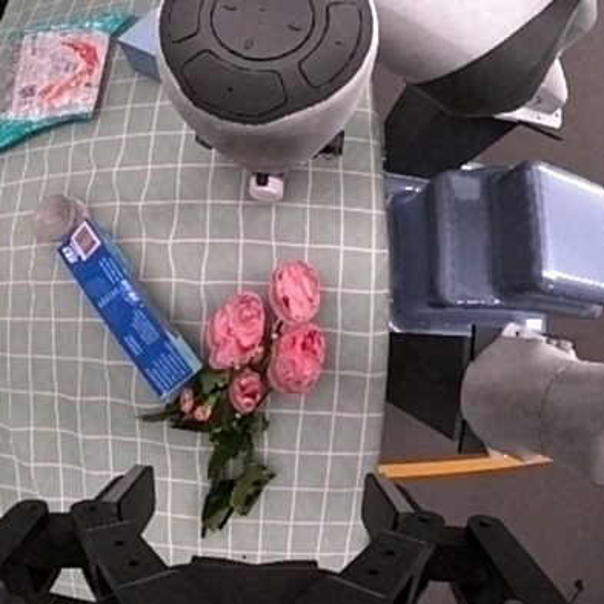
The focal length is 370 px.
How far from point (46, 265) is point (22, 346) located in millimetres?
113

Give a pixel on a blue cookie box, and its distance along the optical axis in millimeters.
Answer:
[82,257], 349 millimeters

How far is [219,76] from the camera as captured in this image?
0.103 meters

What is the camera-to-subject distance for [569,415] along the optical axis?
26.8 centimetres

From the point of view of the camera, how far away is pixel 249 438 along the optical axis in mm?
397

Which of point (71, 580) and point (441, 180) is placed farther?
point (441, 180)

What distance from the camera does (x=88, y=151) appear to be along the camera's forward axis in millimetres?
415

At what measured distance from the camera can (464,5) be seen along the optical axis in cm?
12.2

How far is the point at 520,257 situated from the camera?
493mm

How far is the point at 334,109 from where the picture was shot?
0.118 m

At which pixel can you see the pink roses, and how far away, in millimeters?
[200, 409], 355 millimeters

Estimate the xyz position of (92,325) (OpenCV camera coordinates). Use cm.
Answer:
(-25.2, 2.1, 40.2)

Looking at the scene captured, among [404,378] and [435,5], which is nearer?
[435,5]

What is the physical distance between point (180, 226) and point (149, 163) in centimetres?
9.8

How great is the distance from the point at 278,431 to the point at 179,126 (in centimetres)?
40.3

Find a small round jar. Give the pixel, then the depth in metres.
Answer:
(51, 217), 0.368 metres

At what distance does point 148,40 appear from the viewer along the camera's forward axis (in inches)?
14.23

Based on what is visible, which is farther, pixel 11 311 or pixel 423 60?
pixel 11 311

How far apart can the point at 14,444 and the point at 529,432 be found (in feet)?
2.103

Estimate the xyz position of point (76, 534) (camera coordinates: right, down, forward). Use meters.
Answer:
(-0.063, 0.063, 0.076)
